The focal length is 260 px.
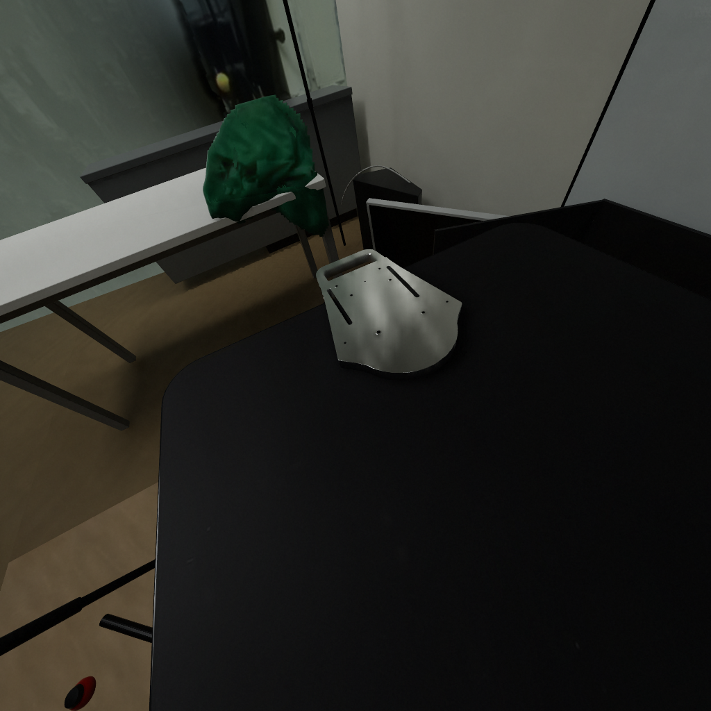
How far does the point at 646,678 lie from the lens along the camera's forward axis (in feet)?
0.545

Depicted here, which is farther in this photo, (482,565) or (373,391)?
(373,391)

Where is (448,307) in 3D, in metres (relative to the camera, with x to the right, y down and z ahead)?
(0.130, -0.066, 0.362)

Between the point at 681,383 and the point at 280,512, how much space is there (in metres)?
0.432

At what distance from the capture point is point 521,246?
444mm

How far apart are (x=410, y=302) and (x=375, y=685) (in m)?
0.375

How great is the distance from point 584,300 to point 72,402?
5.398 feet

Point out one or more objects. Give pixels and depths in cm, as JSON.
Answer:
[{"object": "silver metal plate", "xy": [389, 311], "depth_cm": 37.7}]

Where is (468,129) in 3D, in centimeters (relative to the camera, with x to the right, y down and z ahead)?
(45.2, -90.5, 103.9)

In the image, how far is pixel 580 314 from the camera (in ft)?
1.119

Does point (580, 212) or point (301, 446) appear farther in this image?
point (580, 212)

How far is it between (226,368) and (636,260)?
1.019 metres

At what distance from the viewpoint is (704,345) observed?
0.289m

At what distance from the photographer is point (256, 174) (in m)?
0.834

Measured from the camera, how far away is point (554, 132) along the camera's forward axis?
2.526 ft

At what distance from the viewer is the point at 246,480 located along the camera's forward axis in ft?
0.930

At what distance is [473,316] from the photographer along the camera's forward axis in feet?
1.209

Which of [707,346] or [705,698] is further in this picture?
[707,346]
